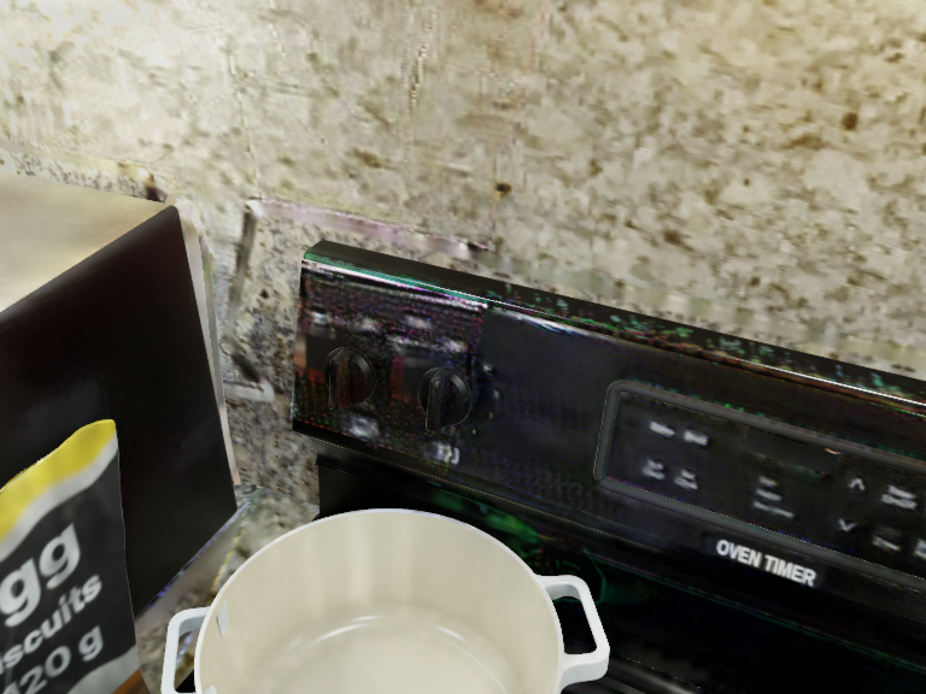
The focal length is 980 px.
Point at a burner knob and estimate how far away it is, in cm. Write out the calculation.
Position in the image: (437, 390)
Opposite edges: (437, 367), (452, 425)
Span in the image = sqrt((452 - 437)**2 + (425 - 367)**2) = 60 px
Actual span ~ 4.4 cm
Depth = focal length * actual span / span in the image = 980 * 4.4 / 60 = 71.9 cm
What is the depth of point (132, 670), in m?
0.762
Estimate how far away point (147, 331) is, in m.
0.813
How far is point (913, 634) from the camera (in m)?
0.621
